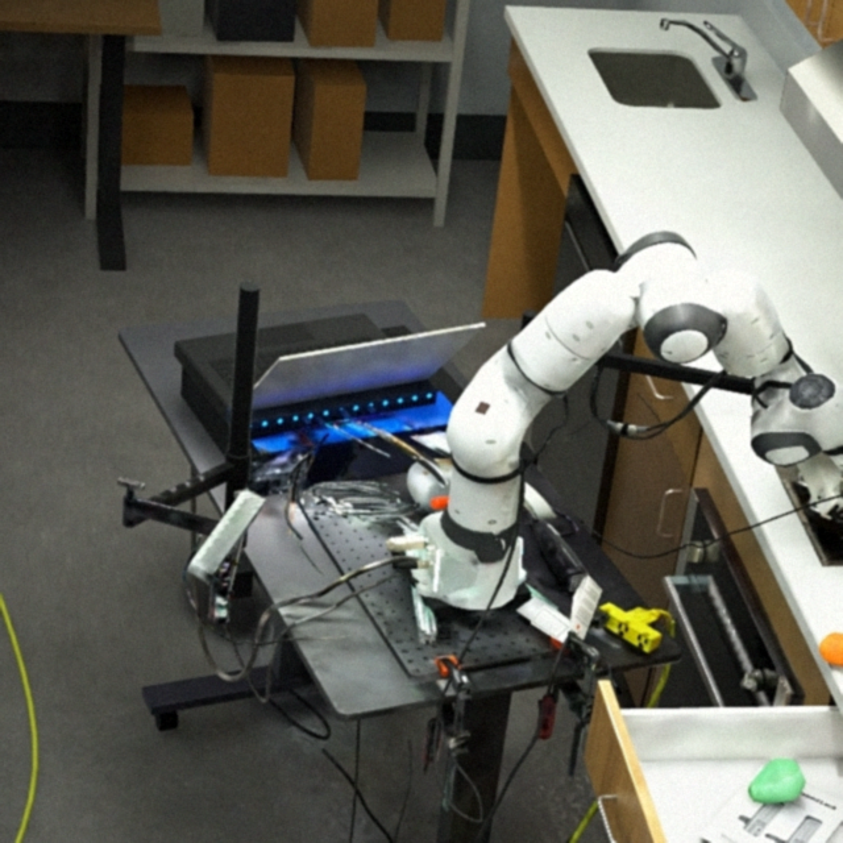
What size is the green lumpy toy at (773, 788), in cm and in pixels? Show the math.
Real span ≈ 8.1 cm
Edge pixels: (759, 803), (798, 764)
Apparent span = √((798 - 759)² + (803 - 764)²) = 55 px
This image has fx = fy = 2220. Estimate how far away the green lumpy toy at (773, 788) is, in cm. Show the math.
Distance from the camera = focal length × real span / apparent span = 2220 × 8.1 / 55 = 326.9 cm
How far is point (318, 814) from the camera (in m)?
4.247
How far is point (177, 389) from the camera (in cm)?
409.4
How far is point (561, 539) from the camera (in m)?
3.736
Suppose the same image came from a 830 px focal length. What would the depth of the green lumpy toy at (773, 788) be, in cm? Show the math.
Distance from the camera = focal length × real span / apparent span = 830 × 8.1 / 55 = 122.2 cm
